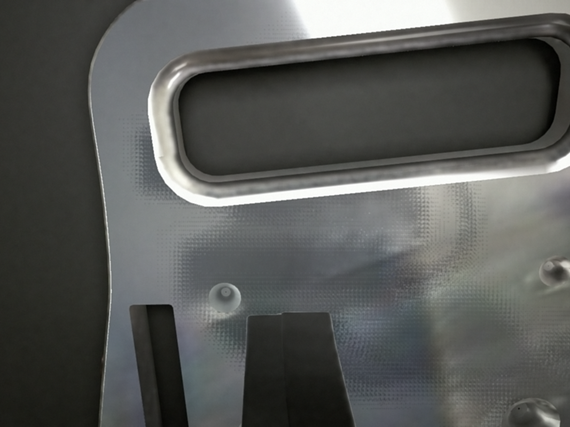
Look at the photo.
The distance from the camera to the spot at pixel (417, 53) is 18cm.
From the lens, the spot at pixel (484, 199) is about 16cm away.
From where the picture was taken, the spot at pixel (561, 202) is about 16cm away.
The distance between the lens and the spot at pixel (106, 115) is 16cm.
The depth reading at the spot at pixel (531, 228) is 17cm.
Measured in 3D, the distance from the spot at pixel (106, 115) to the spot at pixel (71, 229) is 4cm.
